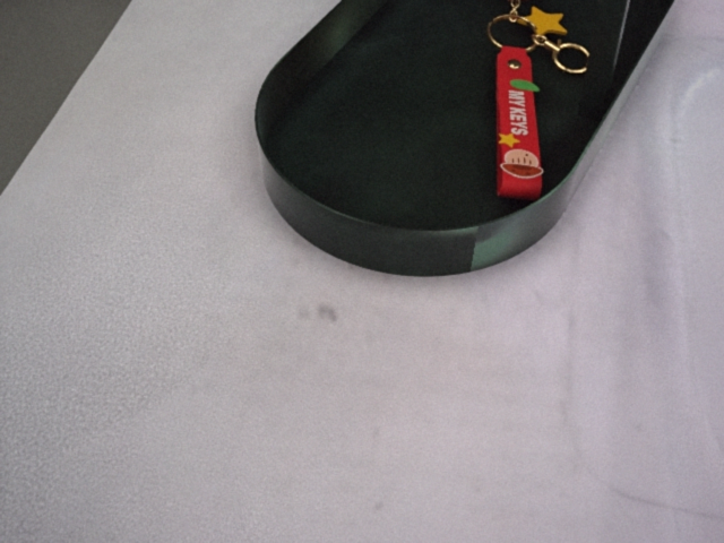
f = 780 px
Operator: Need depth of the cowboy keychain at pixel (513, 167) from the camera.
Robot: 35.4cm or so.
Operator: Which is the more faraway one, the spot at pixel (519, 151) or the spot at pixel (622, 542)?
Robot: Looks like the spot at pixel (519, 151).
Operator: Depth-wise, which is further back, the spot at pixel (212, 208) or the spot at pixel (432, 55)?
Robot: That's the spot at pixel (432, 55).
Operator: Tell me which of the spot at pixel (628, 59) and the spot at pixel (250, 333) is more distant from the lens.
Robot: Farther: the spot at pixel (628, 59)
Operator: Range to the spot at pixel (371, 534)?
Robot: About 26.6cm from the camera.
